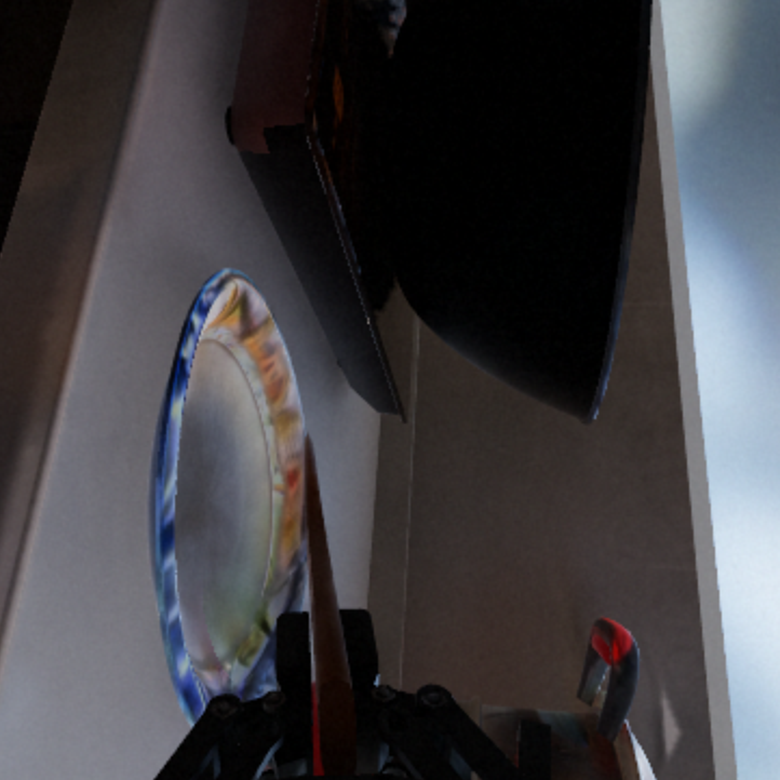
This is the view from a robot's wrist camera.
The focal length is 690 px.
- Compared with the jaws, is the black wok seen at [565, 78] on the left or the right?
- right
- find the forward offset of the black wok from the fingertips along the approach axis
Report lengths in cm. A rough figure will do.
- around 20 centimetres
